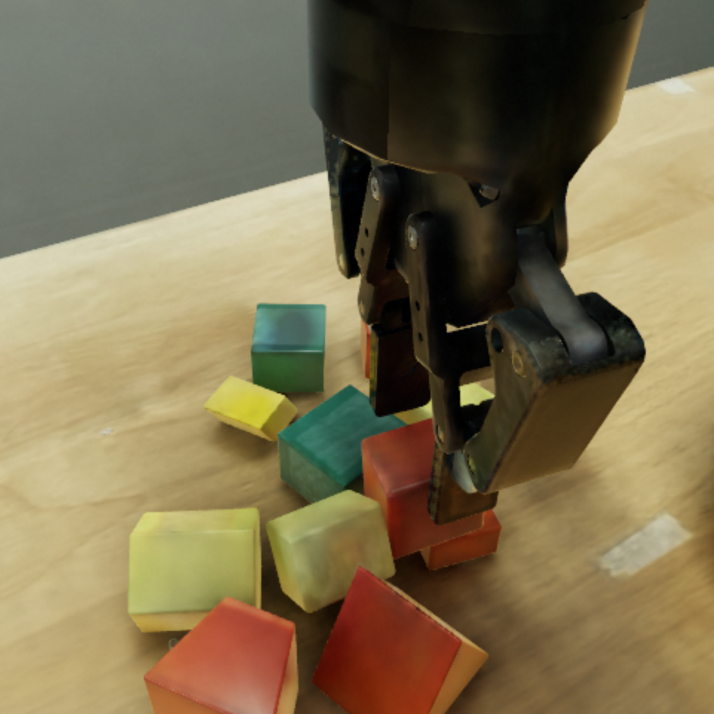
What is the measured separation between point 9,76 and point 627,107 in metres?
0.482

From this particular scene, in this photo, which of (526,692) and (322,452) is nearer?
(526,692)

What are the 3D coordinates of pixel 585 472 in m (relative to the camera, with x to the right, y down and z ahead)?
(0.095, 0.048, 0.355)

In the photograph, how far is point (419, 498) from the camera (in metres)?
0.283

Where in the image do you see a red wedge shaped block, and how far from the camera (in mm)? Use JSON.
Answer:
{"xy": [425, 658], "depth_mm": 259}

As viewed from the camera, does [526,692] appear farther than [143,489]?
No

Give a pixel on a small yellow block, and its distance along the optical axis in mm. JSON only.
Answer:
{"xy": [259, 413], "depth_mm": 350}

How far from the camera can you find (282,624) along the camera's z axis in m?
0.256

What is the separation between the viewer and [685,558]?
0.324 m

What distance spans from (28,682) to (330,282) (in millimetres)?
237

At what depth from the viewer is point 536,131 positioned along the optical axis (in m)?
0.173

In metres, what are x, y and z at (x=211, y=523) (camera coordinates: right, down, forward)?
(-0.049, 0.056, 0.290)

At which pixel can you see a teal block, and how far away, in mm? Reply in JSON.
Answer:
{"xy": [300, 333], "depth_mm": 378}

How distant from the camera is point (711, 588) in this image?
315mm

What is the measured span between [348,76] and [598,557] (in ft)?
0.723

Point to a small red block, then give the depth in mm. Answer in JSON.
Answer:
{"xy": [466, 551], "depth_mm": 316}

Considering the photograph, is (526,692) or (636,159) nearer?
(526,692)

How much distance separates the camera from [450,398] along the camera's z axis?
0.226 metres

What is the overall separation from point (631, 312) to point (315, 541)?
235mm

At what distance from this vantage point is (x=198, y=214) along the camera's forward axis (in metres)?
0.494

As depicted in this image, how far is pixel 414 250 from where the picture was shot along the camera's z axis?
212 mm
